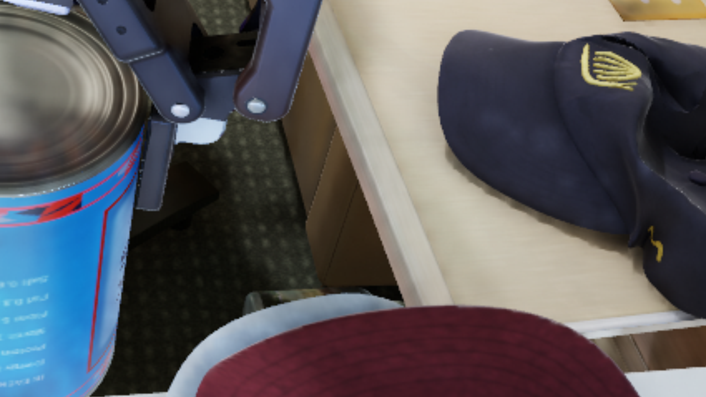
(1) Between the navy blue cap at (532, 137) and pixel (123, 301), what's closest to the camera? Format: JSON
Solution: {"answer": "navy blue cap at (532, 137)"}
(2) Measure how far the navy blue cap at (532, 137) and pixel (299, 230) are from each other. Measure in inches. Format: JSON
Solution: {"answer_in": 35.5}
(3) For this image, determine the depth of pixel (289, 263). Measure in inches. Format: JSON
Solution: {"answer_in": 59.5}
